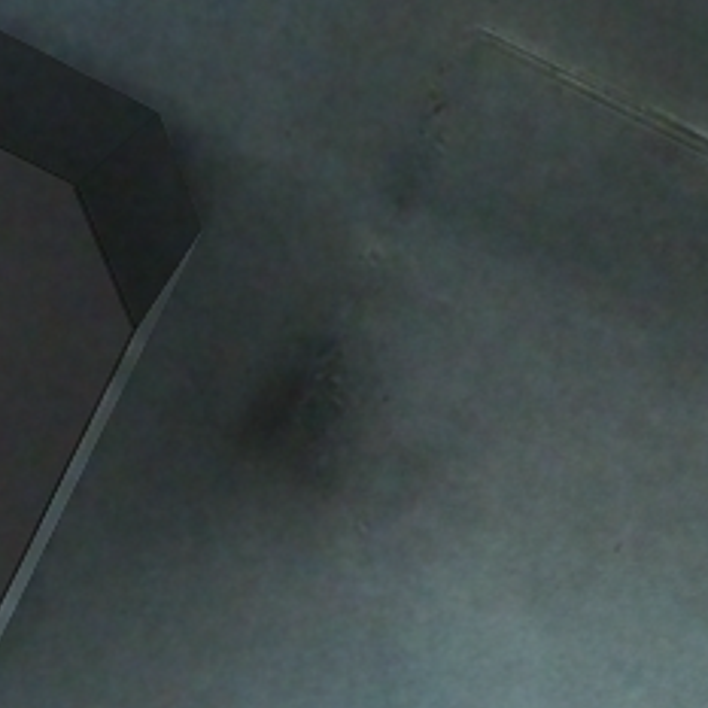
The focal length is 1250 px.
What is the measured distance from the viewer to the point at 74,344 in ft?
2.382

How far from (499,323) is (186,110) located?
28.4 centimetres

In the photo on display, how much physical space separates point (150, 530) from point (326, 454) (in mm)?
162

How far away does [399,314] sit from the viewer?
0.974 meters

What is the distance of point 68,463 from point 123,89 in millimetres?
306

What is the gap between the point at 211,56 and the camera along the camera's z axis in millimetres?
911

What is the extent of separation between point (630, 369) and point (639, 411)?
1.50 inches

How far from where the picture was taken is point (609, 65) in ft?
2.926

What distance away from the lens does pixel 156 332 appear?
993mm

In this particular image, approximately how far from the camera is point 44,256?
708 millimetres

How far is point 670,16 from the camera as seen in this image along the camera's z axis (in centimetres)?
87.6

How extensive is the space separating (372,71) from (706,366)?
34.8cm

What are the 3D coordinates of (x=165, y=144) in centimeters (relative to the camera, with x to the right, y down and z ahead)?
(-12.9, -14.5, 88.0)

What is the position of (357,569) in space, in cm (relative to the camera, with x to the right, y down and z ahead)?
(0.4, 18.1, 106.0)

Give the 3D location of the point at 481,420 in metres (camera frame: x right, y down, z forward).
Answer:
(0.103, 0.054, 1.003)

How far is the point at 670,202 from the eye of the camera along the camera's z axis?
92.6cm

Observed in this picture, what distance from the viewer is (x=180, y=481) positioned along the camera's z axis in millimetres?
1040
